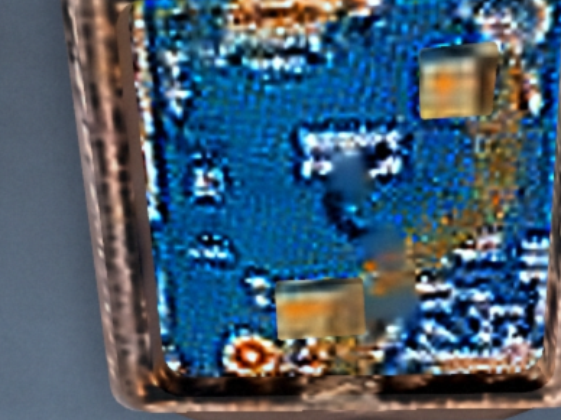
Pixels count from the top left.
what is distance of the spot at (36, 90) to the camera 3.6 inches.
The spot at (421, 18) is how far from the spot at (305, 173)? 0.6 inches or so.
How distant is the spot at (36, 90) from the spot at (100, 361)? They're about 1.1 inches apart.
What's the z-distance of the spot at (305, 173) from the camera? The depth is 3.3 inches.
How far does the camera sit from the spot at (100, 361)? That's 4.0 inches.
